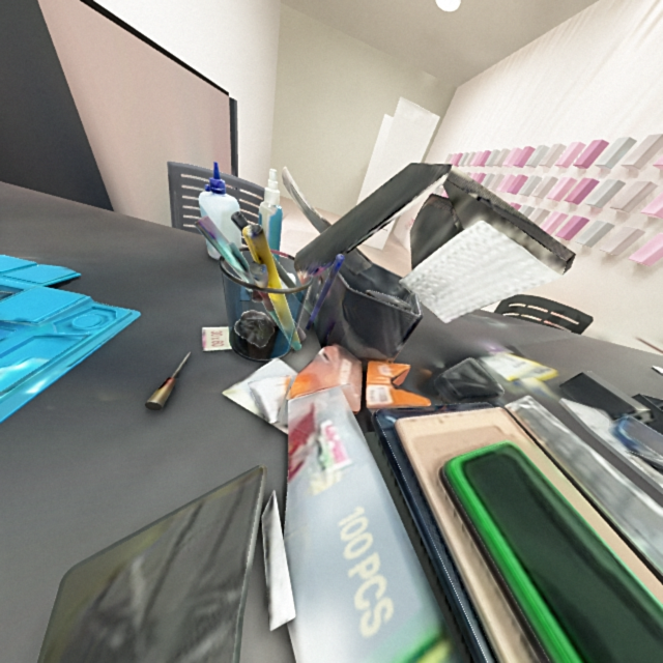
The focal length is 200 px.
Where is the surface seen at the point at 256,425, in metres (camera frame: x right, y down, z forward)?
(-0.067, 0.083, 0.177)

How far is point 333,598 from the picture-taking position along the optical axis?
4.29 inches

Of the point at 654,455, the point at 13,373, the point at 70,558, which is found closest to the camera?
the point at 70,558

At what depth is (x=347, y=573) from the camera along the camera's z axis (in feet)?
0.384

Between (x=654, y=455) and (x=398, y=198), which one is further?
(x=654, y=455)

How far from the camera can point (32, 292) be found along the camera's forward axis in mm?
200

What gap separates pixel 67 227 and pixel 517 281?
2.168 ft

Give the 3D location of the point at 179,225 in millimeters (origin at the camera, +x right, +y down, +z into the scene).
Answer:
(-663, -464, 870)

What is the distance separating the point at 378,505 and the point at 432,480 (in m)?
0.046

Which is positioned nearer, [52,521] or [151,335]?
[52,521]

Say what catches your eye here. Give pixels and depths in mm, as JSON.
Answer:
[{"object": "small square packet", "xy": [213, 337], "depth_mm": 233}, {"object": "phone", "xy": [595, 614], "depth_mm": 106}]

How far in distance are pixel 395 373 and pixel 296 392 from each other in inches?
4.55

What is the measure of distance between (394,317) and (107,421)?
0.836ft

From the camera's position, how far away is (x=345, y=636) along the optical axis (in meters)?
0.101

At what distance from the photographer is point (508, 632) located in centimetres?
10.7

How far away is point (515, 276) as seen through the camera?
24.0cm

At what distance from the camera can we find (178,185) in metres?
0.809

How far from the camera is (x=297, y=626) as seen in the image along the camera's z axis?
0.100 m
